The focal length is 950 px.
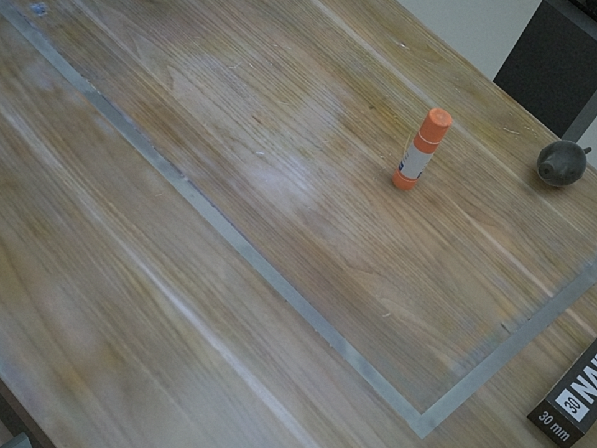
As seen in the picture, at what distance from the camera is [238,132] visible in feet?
3.363

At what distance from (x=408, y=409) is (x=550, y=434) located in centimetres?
13.9

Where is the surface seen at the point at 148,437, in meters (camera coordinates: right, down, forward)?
(-0.124, 0.175, 0.775)

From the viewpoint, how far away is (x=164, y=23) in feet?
3.610

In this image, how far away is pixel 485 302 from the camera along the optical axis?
3.211 ft

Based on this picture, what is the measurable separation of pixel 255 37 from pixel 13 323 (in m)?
0.493

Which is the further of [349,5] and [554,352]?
[349,5]

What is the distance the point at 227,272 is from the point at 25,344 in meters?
0.204

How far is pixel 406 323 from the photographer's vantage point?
0.930m

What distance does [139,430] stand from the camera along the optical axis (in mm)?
777

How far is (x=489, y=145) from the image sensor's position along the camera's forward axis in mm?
1137

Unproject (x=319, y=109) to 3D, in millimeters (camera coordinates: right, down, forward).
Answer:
(24, -131, 1087)

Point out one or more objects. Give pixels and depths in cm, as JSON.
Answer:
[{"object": "black box", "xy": [568, 406], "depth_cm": 87.8}, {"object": "orange glue stick", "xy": [415, 155], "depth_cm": 100.7}, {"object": "black air blower", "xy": [569, 162], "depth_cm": 107.9}]

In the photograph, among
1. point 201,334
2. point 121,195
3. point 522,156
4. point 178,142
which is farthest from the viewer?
point 522,156

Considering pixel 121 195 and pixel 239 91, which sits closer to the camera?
pixel 121 195

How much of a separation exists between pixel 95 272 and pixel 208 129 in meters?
0.232

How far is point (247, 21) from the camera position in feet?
3.766

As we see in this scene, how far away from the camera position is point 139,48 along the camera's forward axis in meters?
1.062
